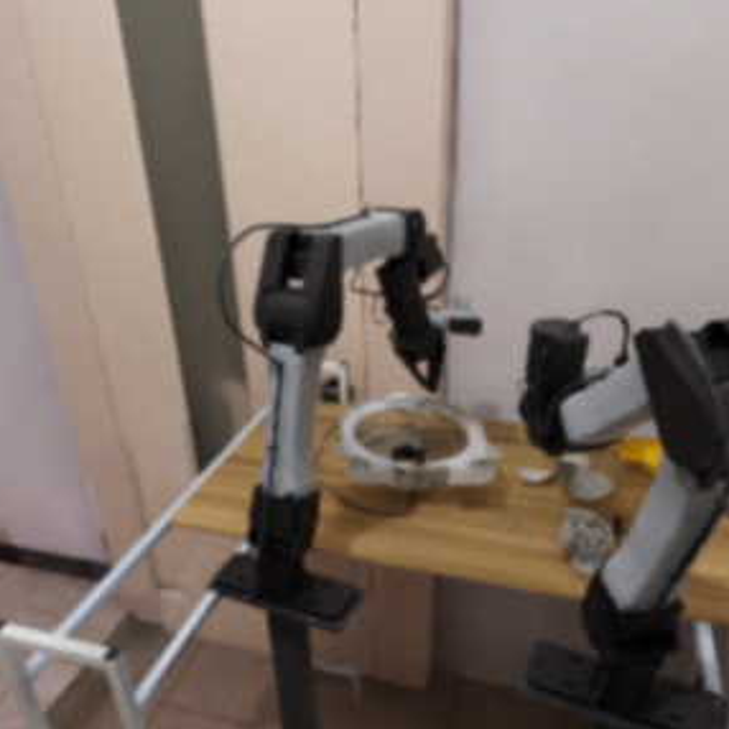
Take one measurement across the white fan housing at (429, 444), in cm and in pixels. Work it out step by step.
Actual size ≈ 26.7 cm
Edges: (342, 431), (502, 456)
Apparent size = √((502 − 342)² + (456 − 431)²) = 162 px
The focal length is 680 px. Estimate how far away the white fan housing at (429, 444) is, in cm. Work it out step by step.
Distance = focal length × actual size / apparent size = 680 × 26.7 / 162 = 112.1 cm
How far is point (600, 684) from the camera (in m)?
0.738
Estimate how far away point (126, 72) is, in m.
1.342
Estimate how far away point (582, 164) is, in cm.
122.8
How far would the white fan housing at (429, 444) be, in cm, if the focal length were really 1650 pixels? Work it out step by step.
Distance = focal length × actual size / apparent size = 1650 × 26.7 / 162 = 271.9 cm
